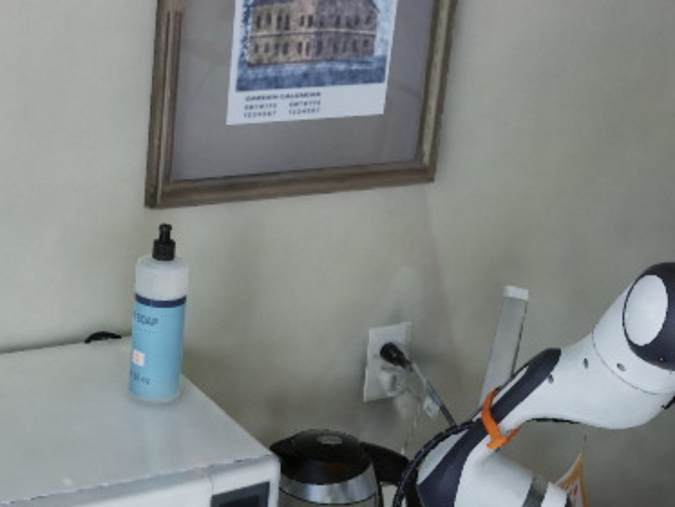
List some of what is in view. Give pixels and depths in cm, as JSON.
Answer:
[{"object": "blue soap bottle", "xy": [156, 372], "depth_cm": 204.2}]

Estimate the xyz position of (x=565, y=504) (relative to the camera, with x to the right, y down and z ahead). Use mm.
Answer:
(256, 281, 1921)

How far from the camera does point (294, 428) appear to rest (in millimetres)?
2471

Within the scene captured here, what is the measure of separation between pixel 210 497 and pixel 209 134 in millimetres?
529

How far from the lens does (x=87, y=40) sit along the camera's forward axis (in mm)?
2088

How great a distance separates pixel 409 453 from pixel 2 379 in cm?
75.3

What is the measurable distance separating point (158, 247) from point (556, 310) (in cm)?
87.4

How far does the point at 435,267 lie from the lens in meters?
2.513

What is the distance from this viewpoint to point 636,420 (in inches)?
70.77

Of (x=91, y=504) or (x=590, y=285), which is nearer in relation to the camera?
(x=91, y=504)

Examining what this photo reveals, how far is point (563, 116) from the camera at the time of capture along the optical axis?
8.370 feet

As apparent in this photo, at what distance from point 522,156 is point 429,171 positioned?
18.0 centimetres

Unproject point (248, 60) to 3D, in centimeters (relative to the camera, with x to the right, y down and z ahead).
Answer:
(-11.3, -24.6, 221.6)

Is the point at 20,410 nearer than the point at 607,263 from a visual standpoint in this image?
Yes

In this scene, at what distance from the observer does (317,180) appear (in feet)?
7.639

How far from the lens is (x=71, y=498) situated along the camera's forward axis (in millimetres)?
1824

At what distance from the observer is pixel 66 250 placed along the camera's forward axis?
7.115ft

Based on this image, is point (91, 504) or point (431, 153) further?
point (431, 153)
